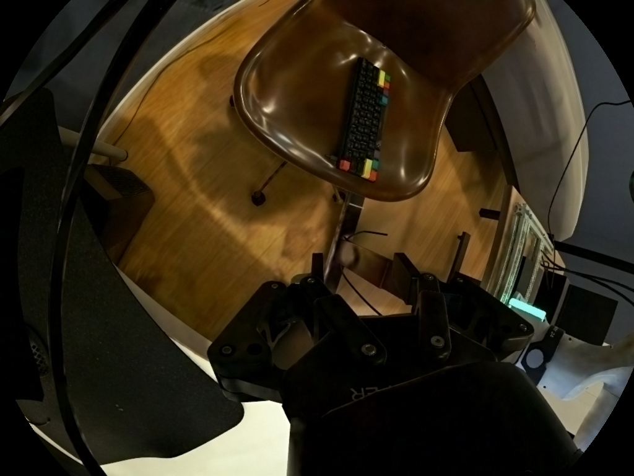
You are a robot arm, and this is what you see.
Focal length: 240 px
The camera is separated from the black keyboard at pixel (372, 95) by 452mm.
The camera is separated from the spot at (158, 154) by 701mm.
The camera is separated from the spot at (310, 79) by 420mm.
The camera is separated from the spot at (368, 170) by 474mm.
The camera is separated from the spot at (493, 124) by 894mm.
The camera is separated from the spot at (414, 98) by 534mm.
